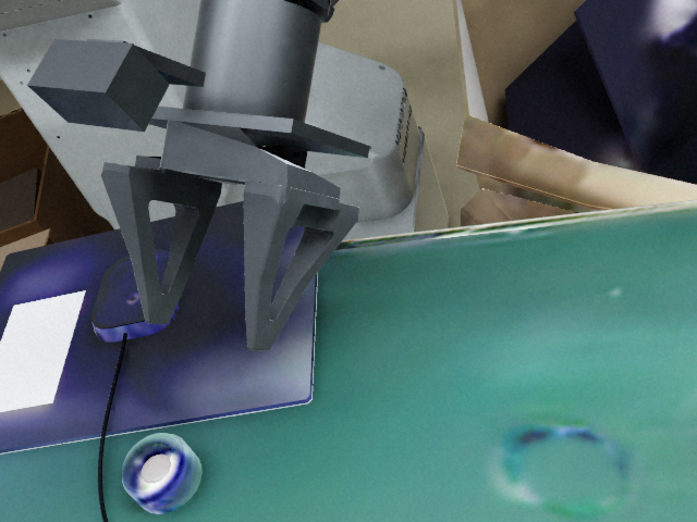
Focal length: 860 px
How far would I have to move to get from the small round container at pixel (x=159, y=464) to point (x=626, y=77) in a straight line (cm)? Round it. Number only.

70

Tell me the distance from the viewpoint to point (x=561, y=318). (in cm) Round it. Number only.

43

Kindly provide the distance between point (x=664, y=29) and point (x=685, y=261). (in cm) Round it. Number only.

59

